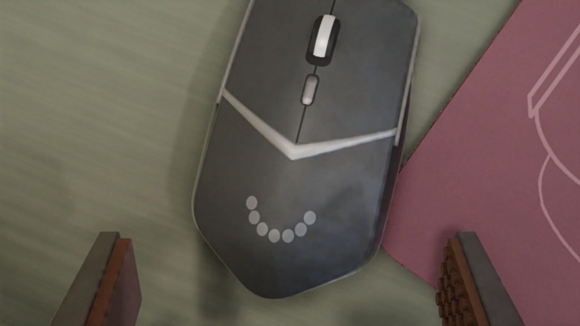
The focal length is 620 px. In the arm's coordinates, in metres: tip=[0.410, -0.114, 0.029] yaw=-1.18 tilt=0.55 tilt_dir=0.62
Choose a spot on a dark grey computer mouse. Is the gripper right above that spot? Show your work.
Dark grey computer mouse: pixel (298, 125)
Spot straight below the gripper: (300, 226)
Gap right in the picture ≈ 0.000 m
Gap up in the picture ≈ 0.030 m
Picture right, in the arm's axes = (cos(yaw), sin(yaw)) = (cos(-1.18), sin(-1.18)) = (0.381, -0.925)
Picture up, in the arm's axes = (-sin(yaw), cos(yaw)) = (0.925, 0.381)
Move = gap right × picture right + gap up × picture up = 0.000 × (0.381, -0.925) + 0.030 × (0.925, 0.381) = (0.028, 0.011) m
Target = tip + move = (0.410, -0.114) + (0.028, 0.011) = (0.438, -0.103) m
Length of the move = √(0.028² + 0.011²) = 0.030 m
Lined up (within 0.02 m)? 0.030 ≥ 0.02, so no
